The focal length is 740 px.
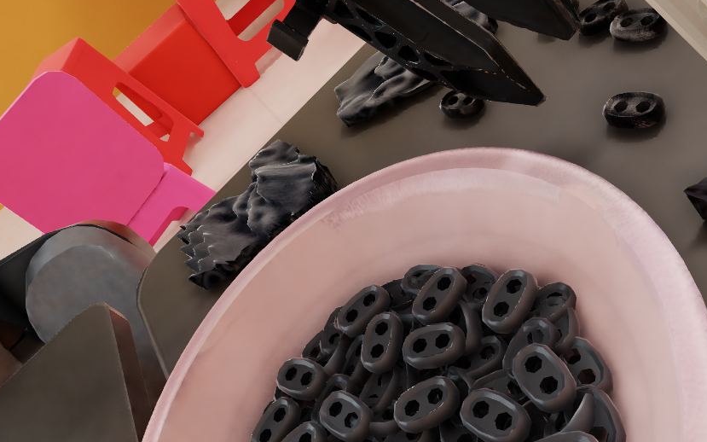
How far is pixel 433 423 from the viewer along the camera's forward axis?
222 mm

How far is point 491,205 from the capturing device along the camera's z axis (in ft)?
0.818

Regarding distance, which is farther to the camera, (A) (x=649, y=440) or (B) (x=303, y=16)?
(B) (x=303, y=16)

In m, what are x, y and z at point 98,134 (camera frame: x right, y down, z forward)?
(-0.475, -0.161, 1.386)

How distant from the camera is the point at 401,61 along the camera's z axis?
24.5cm

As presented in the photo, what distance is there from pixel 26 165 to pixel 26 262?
0.825 m

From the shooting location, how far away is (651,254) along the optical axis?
19.0cm

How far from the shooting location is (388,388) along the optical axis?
0.796 feet

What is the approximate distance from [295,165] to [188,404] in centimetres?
13.5

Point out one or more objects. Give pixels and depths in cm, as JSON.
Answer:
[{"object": "pink chair", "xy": [55, 130], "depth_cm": 133.5}]

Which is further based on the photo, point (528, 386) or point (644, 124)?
point (644, 124)

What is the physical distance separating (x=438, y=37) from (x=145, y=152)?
1.291 m

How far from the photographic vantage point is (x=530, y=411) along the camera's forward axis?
210 mm

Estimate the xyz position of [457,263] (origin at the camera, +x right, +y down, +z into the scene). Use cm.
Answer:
(3.7, 1.5, 26.4)

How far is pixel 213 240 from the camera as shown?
36.7 centimetres

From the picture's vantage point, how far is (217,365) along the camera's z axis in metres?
0.279

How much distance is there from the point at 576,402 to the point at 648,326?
0.099 feet
